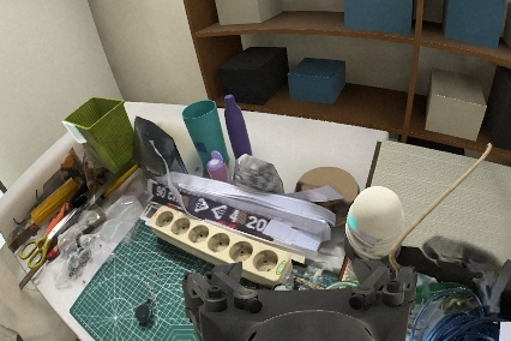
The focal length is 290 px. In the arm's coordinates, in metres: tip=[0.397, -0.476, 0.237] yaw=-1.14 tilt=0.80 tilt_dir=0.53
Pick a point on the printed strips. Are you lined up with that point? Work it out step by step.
Printed strips: pixel (299, 237)
Going straight down, the gripper lands at: (308, 328)
Offset right in the picture ~ -0.006 m
Offset up in the picture ~ 0.147 m
Picture right, in the arm's axes = (cos(yaw), sin(yaw)) = (cos(-1.14), sin(-1.14)) = (0.418, -0.909)
Picture up, in the arm's axes = (-sin(yaw), cos(yaw)) = (0.909, 0.418)
Move = offset right * picture right + offset up * picture up = -0.006 * (0.418, -0.909) + 0.147 * (0.909, 0.418) = (0.131, 0.067) m
Target = tip + move = (0.397, -0.476) + (0.131, 0.067) = (0.528, -0.409) m
Distance to move = sqrt(0.131**2 + 0.067**2) = 0.147 m
Lined up (within 0.02 m)? 0.147 >= 0.02, so no
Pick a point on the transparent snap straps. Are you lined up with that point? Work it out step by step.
Transparent snap straps: pixel (294, 270)
Going straight down, the gripper lands at: (308, 328)
Offset right in the picture ~ -0.016 m
Offset up in the picture ~ 0.085 m
Picture right, in the arm's axes = (cos(yaw), sin(yaw)) = (cos(-1.14), sin(-1.14)) = (0.418, -0.909)
Picture up, in the arm's axes = (-sin(yaw), cos(yaw)) = (0.909, 0.418)
Move = offset right * picture right + offset up * picture up = -0.016 * (0.418, -0.909) + 0.085 * (0.909, 0.418) = (0.071, 0.050) m
Target = tip + move = (0.397, -0.476) + (0.071, 0.050) = (0.468, -0.426) m
Distance to move = sqrt(0.071**2 + 0.050**2) = 0.087 m
Lined up (within 0.02 m)? 0.087 >= 0.02, so no
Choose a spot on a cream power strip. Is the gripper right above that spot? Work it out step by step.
Cream power strip: pixel (196, 240)
Going straight down, the gripper lands at: (308, 328)
Offset right in the picture ~ -0.191 m
Offset up in the picture ~ 0.158 m
Picture right, in the arm's axes = (cos(yaw), sin(yaw)) = (cos(-1.14), sin(-1.14)) = (0.418, -0.909)
Picture up, in the arm's axes = (-sin(yaw), cos(yaw)) = (0.909, 0.418)
Move = offset right * picture right + offset up * picture up = -0.191 * (0.418, -0.909) + 0.158 * (0.909, 0.418) = (0.064, 0.240) m
Target = tip + move = (0.397, -0.476) + (0.064, 0.240) = (0.461, -0.236) m
Distance to move = sqrt(0.064**2 + 0.240**2) = 0.248 m
Lined up (within 0.02 m)? 0.248 >= 0.02, so no
